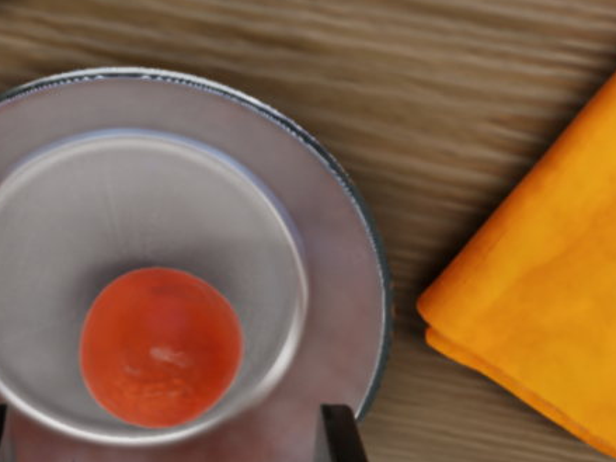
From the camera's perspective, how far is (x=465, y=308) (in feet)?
0.838

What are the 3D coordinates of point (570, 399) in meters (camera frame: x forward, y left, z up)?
(0.267, -0.071, -0.046)

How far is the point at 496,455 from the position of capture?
296mm

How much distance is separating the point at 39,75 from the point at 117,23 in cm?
2.4

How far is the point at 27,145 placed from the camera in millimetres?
234

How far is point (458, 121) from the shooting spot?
0.836ft

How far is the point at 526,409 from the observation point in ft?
0.956

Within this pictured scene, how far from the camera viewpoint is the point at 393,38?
0.803ft

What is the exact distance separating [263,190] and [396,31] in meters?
0.052

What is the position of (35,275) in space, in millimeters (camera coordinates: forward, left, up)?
(253, 75, -12)

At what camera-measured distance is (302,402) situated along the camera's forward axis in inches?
10.50

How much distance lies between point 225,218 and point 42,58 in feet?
0.207

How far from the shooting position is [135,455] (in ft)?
0.896

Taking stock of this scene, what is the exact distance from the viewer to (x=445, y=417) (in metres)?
0.289

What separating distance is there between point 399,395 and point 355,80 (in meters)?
0.095

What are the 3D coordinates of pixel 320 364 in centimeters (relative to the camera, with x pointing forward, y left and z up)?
(26.4, -0.3, -3.7)
